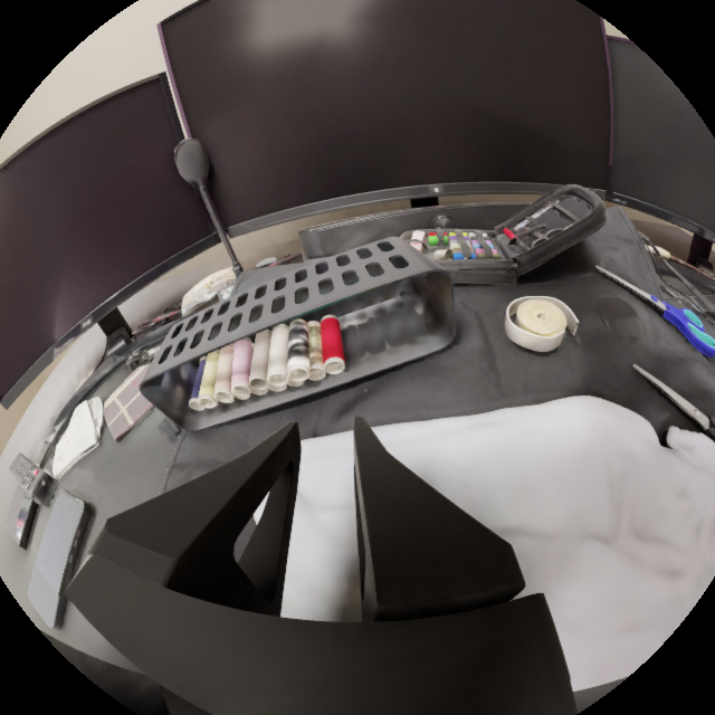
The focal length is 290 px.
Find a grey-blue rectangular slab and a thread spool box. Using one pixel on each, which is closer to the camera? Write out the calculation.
Grey-blue rectangular slab: at (67, 507), depth ≈ 17.0 cm
Thread spool box: at (371, 302), depth ≈ 27.8 cm
Compare the depths: 17.0 < 27.8
Answer: grey-blue rectangular slab
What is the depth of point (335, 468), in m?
0.168
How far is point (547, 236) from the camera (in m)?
0.242
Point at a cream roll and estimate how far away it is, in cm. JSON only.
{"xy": [545, 312], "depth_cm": 20.5}
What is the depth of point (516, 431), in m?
0.151
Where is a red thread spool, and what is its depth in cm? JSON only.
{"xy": [330, 346], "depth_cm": 23.5}
